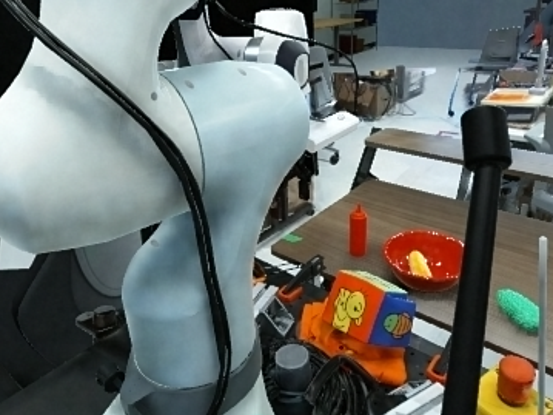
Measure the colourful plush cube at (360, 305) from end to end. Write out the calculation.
Real span ≈ 11.7 cm
Endpoints: (329, 293), (412, 326)
Span in pixels = √((412 - 329)² + (326 - 293)²) = 89 px
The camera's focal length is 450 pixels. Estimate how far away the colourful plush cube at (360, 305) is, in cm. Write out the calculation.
Depth = focal length × real span / span in pixels = 450 × 11.7 / 89 = 59.2 cm
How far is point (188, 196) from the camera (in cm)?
29.6
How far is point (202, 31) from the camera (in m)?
0.611
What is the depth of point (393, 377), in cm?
58.3
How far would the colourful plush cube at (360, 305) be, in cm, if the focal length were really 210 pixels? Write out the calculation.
Depth = focal length × real span / span in pixels = 210 × 11.7 / 89 = 27.6 cm
